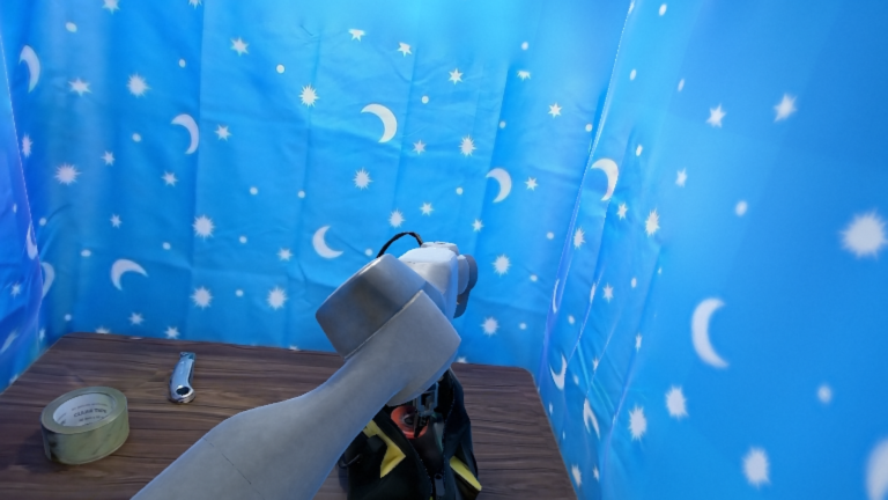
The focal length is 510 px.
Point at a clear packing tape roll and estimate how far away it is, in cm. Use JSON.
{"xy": [86, 443], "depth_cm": 79.5}
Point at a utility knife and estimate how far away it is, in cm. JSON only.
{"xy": [183, 370], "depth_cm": 102.4}
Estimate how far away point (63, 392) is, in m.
0.941
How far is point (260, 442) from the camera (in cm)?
33.7
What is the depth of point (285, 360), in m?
1.134
